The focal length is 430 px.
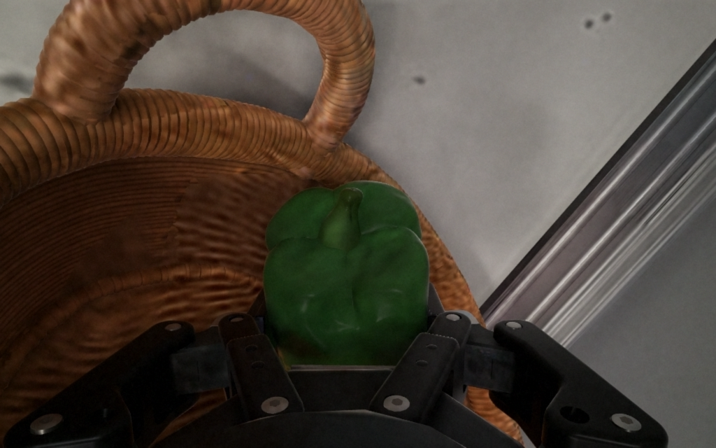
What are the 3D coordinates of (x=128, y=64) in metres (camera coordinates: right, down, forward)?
(-0.054, -0.037, 0.101)

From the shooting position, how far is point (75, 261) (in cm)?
14.9

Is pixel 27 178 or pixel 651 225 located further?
pixel 651 225

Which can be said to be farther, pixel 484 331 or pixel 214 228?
pixel 214 228

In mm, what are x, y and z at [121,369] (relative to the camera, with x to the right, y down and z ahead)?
(-62, 38, 114)

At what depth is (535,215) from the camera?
0.269m

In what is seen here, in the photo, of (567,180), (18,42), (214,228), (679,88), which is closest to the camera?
(18,42)

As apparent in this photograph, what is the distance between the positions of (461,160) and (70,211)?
0.175 metres

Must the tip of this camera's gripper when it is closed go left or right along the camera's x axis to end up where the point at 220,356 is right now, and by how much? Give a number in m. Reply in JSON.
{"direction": "left", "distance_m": 0.040}

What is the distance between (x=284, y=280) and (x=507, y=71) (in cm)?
15.2

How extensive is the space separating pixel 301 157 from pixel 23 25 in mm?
99

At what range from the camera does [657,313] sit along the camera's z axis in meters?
0.391

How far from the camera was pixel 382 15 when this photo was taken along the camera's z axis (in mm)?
179

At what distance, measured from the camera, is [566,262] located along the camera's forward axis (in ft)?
1.330

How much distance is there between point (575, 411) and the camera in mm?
98

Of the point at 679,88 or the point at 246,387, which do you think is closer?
the point at 246,387

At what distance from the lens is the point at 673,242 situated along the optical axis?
0.405m

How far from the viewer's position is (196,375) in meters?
0.139

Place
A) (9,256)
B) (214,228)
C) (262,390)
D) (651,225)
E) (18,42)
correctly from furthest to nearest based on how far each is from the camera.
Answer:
(651,225), (214,228), (18,42), (9,256), (262,390)

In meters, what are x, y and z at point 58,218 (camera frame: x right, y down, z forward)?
(-0.090, -0.002, 0.130)

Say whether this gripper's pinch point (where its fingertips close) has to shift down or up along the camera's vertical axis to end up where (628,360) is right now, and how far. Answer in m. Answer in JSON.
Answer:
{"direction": "down", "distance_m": 0.090}

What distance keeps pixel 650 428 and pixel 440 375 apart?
4.5cm

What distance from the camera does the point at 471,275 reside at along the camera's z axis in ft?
0.896

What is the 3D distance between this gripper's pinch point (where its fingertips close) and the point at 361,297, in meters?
0.051

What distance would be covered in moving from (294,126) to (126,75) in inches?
2.71

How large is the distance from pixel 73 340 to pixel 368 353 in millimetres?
105

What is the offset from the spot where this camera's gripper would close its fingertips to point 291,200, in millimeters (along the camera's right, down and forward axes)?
(-23, -43, -19)
